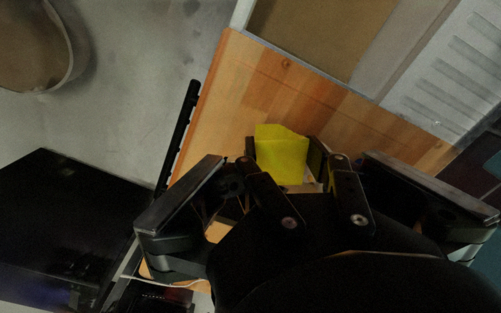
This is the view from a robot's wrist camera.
Work out how far the gripper fingertips are from the black bar handle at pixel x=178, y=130.
About 166 millimeters

